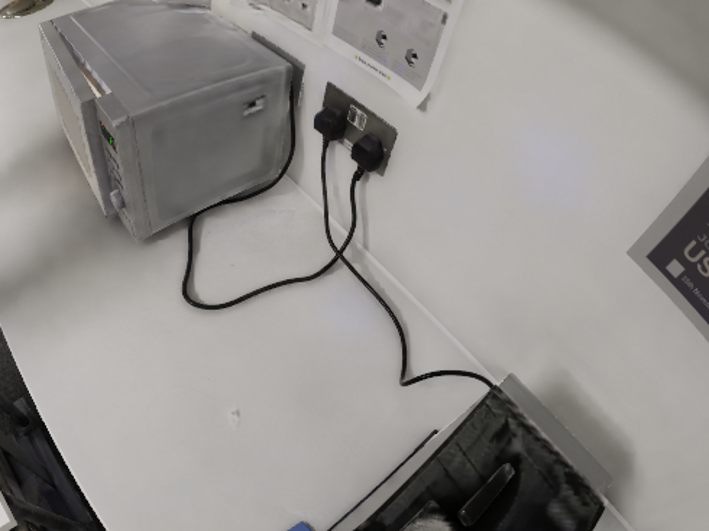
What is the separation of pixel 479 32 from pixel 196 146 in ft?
1.38

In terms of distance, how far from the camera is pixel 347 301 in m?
0.74

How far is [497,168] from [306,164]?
382mm

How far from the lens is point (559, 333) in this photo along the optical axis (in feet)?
1.87

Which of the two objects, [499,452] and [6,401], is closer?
[499,452]

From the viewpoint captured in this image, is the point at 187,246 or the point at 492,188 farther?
the point at 187,246

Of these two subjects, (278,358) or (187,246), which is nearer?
(278,358)

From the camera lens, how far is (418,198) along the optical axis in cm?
65.4

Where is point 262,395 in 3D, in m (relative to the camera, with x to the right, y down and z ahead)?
(-0.124, 0.177, 0.611)

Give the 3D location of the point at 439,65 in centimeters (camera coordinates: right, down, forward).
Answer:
(10.4, -23.8, 51.9)

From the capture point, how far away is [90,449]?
50.4 centimetres

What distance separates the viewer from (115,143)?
0.55 metres

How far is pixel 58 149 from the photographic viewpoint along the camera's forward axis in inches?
31.72

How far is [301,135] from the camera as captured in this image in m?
0.78

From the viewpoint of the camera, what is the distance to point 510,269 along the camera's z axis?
0.59 metres

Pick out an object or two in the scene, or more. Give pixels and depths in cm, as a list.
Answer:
- silver microwave (151, 123): 55.6 cm
- socket (371, 119): 64.1 cm
- black power plug (329, 120): 66.8 cm

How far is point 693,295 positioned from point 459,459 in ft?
0.99

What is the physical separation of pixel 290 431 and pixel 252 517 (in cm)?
12.6
